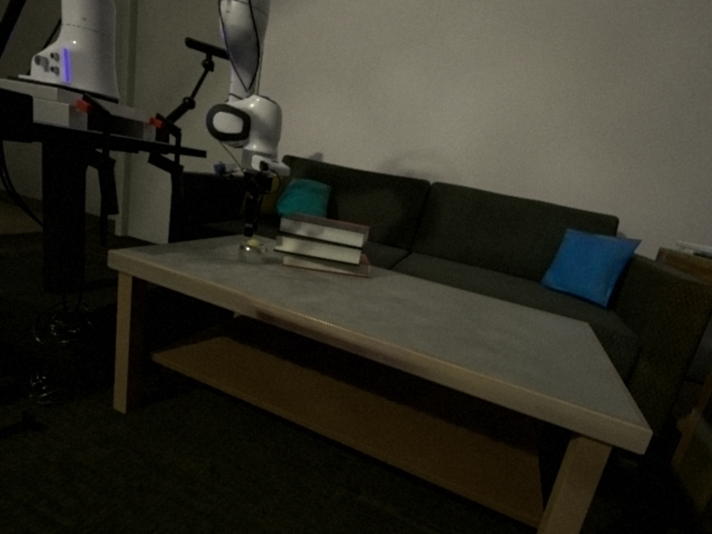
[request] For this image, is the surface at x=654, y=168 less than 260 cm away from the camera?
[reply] Yes.
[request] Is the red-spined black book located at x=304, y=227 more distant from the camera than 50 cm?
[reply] Yes.
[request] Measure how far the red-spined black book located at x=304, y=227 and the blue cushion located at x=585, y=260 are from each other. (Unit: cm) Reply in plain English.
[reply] The Euclidean distance from the red-spined black book located at x=304, y=227 to the blue cushion located at x=585, y=260 measures 108 cm.
